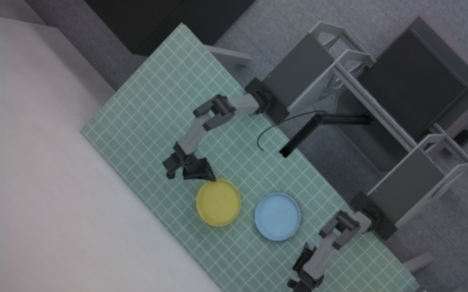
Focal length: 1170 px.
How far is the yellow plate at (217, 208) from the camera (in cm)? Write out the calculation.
Actual span: about 18.2 cm
Edges: (218, 178), (218, 226)
Span in the image = 226 - 178 = 48 px
Distance from the camera = focal length * actual span / span in the image = 1170 * 18.2 / 48 = 443.6 cm
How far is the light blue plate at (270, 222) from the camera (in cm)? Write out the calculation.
Actual span: about 18.3 cm
Edges: (277, 192), (277, 240)
Span in the image = 240 - 192 = 48 px
Distance from the camera = focal length * actual span / span in the image = 1170 * 18.3 / 48 = 446.1 cm
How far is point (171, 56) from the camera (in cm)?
463.9
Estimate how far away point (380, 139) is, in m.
4.738
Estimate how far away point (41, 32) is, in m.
5.416
